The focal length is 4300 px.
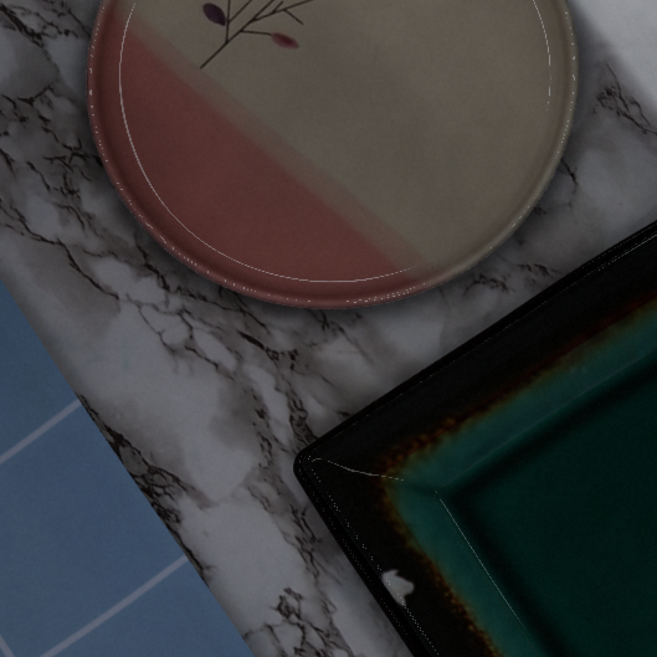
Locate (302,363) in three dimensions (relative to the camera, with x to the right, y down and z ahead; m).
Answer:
(-0.011, 0.015, 1.834)

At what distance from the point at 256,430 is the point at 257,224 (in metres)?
0.090

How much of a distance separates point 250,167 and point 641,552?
0.240 meters

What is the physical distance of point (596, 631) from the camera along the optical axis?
1776 mm

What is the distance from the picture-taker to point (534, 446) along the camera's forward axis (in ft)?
5.911

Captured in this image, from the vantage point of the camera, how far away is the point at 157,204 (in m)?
1.849

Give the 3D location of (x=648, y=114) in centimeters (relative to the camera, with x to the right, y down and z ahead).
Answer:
(13.9, -9.2, 185.9)

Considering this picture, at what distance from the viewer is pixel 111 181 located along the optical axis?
1.862 meters

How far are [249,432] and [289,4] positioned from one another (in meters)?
0.192

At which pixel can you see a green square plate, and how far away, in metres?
[594,614], 1.778 metres

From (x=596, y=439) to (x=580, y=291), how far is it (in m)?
0.062

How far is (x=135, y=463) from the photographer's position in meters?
1.824

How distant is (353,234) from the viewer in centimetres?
184.1

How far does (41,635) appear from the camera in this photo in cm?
180.3

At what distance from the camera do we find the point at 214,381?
1.833 meters
